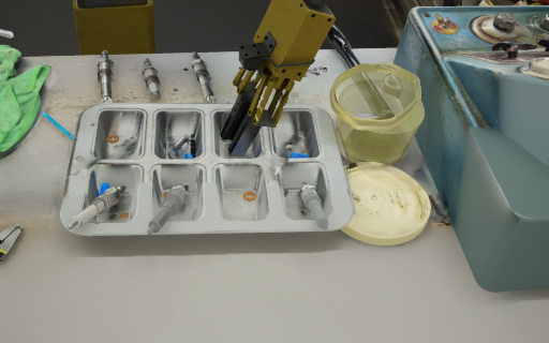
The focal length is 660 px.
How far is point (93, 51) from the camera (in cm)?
139.8
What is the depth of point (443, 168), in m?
0.881
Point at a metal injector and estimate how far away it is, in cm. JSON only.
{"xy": [165, 213], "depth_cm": 75.9}
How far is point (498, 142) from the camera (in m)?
0.792
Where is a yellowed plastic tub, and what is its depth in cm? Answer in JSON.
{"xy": [384, 114], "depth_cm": 97.9}
